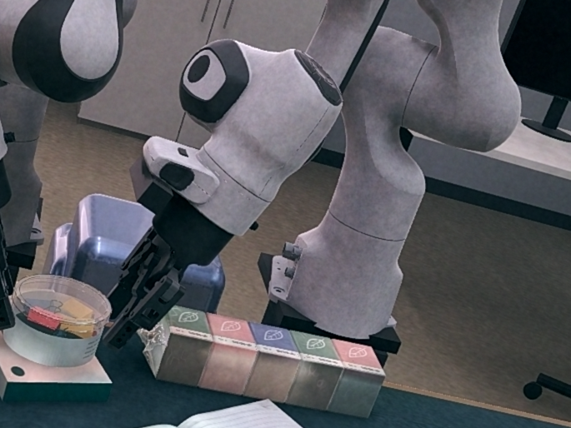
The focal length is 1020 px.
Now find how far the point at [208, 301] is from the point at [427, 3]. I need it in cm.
roughly 48.1 centimeters
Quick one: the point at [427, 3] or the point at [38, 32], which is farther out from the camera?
the point at [427, 3]
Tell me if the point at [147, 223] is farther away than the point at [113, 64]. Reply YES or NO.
YES
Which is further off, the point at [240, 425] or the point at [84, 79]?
the point at [240, 425]
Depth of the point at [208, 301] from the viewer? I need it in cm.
roughly 138.0 centimeters
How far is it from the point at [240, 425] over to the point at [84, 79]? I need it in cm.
roughly 39.6 centimeters
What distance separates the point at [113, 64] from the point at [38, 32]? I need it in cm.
roughly 7.7 centimeters
